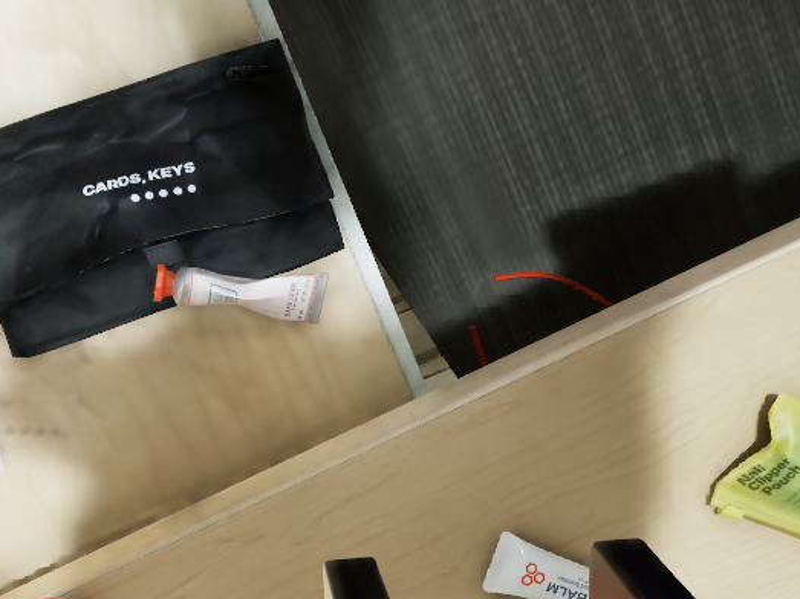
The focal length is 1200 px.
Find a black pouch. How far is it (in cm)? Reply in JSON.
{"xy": [213, 173], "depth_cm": 53.9}
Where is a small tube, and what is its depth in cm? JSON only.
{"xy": [517, 569], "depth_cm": 54.4}
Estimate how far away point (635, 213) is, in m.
1.295
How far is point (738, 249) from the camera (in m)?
0.536
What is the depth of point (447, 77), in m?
1.236
